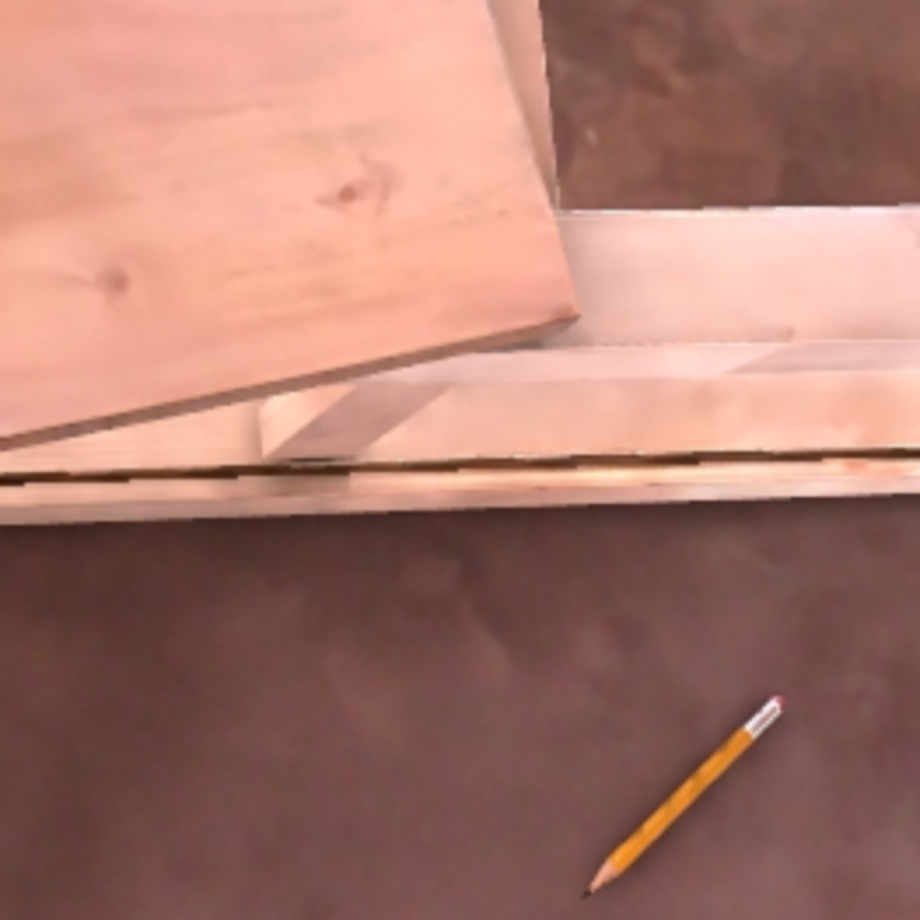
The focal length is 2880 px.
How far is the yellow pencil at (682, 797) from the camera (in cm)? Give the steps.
True size ≈ 12.3 cm
Edges: (582, 898), (781, 699)
Apparent size = √((781 - 582)² + (898 - 699)²) = 281 px
Depth = focal length × true size / apparent size = 2880 × 12.3 / 281 = 126.1 cm
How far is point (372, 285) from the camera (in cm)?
87.3
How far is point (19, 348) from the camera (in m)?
0.846
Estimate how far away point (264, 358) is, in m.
0.860
